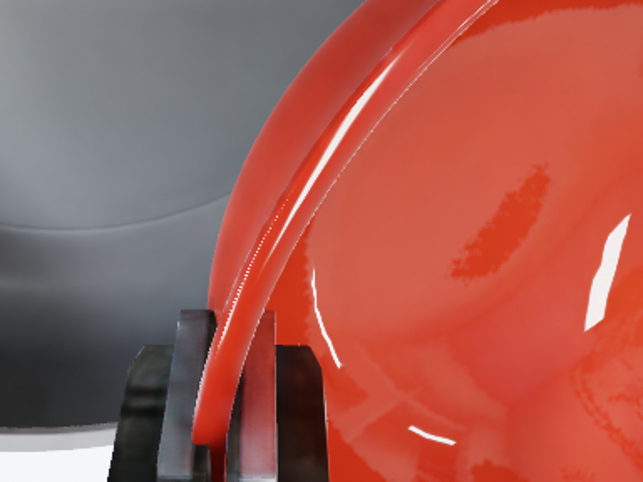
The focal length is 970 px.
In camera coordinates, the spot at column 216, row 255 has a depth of 0.151m.
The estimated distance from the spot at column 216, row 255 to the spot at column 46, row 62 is 0.146m.
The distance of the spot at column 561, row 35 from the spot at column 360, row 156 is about 0.047m.
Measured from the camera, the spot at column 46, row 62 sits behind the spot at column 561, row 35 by 0.081m.
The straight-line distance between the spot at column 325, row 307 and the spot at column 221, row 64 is 0.126m.
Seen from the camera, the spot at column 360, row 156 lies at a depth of 0.183m.
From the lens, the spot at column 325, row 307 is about 0.198m away.
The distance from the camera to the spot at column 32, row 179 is 0.288m.
